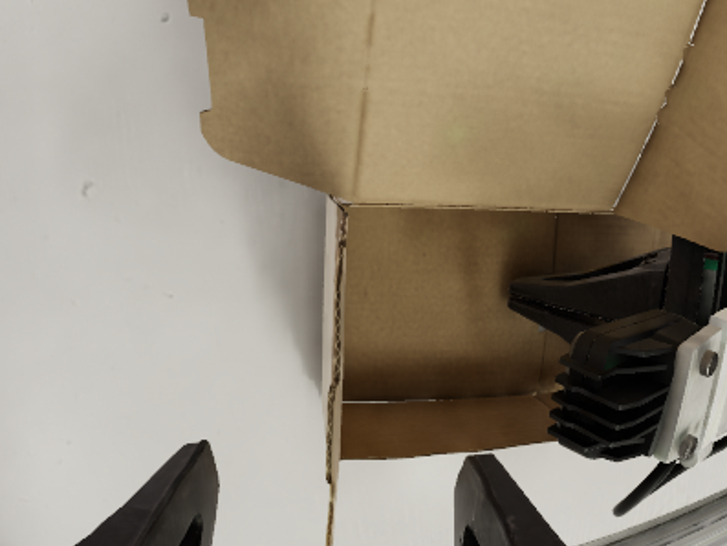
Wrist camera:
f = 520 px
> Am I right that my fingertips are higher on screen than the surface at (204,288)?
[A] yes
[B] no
B
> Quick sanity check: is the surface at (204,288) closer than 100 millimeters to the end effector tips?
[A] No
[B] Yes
A
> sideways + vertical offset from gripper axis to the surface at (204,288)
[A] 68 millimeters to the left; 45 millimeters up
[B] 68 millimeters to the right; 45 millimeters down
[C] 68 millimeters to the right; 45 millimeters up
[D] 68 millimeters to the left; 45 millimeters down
D
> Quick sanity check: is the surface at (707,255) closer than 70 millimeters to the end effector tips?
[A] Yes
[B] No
B
